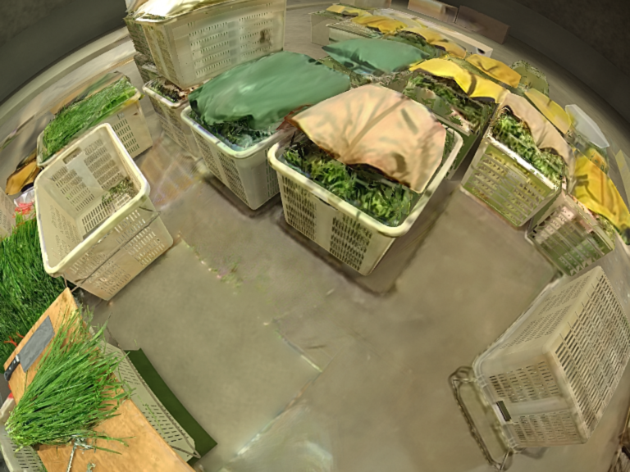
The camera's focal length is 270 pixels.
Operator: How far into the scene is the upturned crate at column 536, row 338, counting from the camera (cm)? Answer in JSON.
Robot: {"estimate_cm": 59.7}
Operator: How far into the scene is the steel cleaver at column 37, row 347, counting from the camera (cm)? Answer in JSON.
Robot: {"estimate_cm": 40.2}
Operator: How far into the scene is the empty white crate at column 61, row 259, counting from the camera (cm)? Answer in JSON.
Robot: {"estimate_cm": 67.5}
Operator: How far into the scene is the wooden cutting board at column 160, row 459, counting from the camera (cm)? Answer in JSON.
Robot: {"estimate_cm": 34.5}
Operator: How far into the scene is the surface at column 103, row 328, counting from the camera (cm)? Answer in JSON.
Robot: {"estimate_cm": 46.0}
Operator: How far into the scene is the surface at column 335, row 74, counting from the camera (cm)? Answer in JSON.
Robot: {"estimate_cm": 100.6}
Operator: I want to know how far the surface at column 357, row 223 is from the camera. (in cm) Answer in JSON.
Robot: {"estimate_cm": 73.6}
